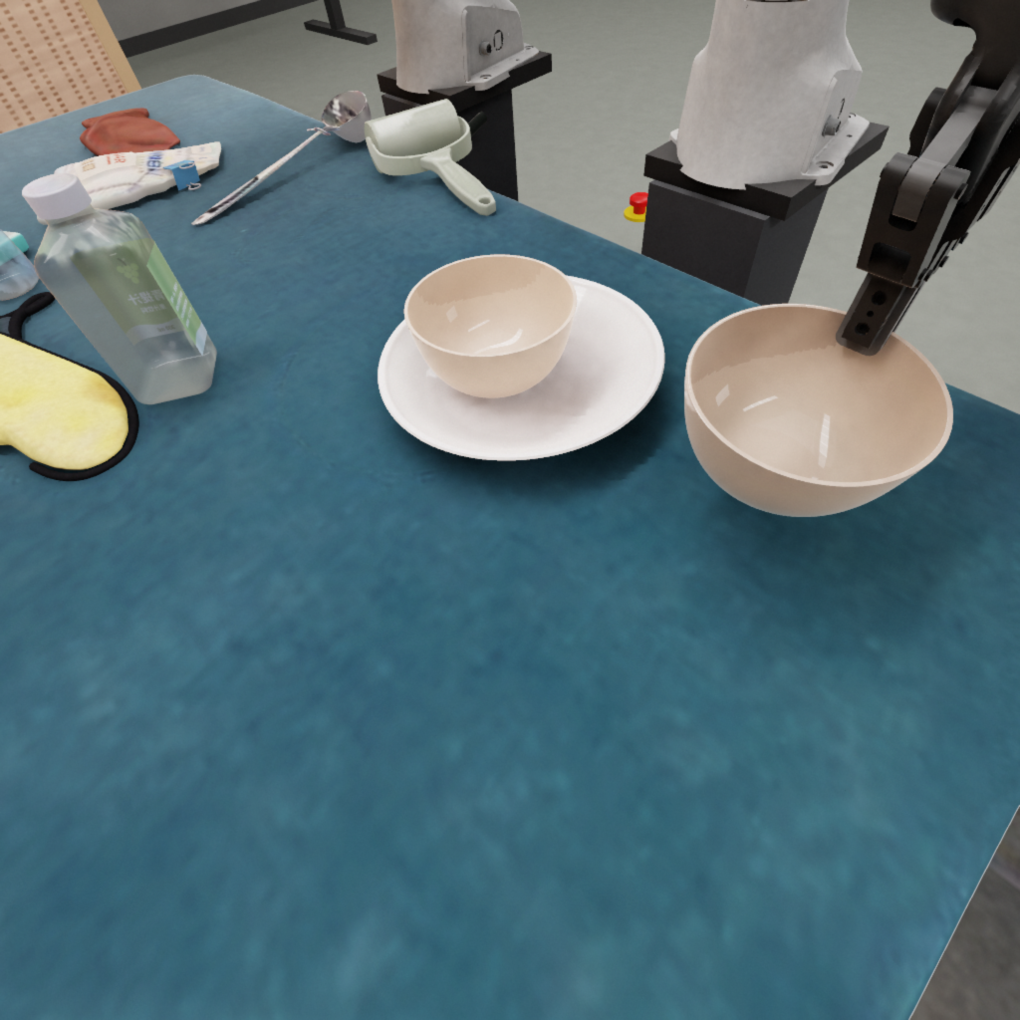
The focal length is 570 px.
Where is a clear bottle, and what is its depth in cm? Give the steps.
Position in the image: (124, 323)
Endpoints: (85, 336), (171, 269)
Apparent size = √((171 − 85)² + (336 − 269)²) = 109 px
True size ≈ 7.7 cm
Distance from the camera = focal length × true size / apparent size = 570 × 7.7 / 109 = 40.3 cm
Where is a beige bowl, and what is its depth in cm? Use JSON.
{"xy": [762, 389], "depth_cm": 32.8}
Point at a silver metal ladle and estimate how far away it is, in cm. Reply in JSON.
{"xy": [346, 112], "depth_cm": 75.2}
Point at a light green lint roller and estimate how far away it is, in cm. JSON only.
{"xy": [429, 137], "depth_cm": 67.1}
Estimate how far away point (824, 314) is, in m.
0.296
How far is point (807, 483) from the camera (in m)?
0.238
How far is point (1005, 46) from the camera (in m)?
0.184
